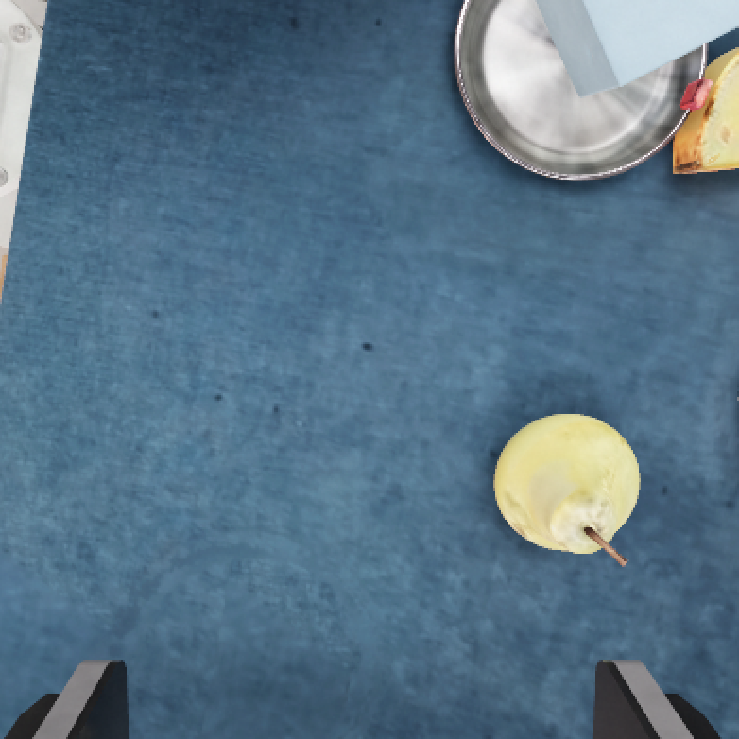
From the lens, the yellow pear seen at x=556, y=482 is about 0.328 m away.
The camera sees the yellow wedge seen at x=736, y=129 at a depth of 0.331 m.
Looking through the camera, the surface at x=189, y=157 is about 0.344 m away.
